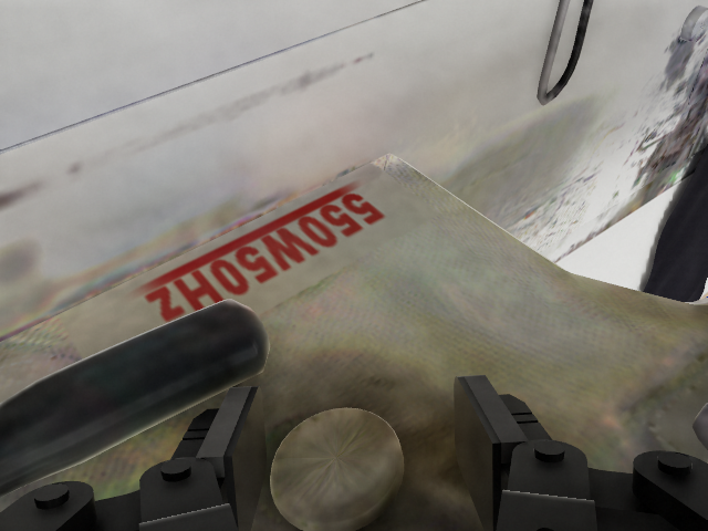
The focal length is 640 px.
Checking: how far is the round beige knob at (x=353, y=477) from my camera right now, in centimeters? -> I'd estimate 15.5cm.
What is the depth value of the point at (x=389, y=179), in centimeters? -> It's 24.9cm away.
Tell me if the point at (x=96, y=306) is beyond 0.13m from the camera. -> yes
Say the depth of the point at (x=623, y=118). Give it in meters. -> Looks like 0.390m.
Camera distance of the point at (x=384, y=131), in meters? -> Roughly 0.264m from the viewpoint.
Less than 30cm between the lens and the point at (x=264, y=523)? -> yes
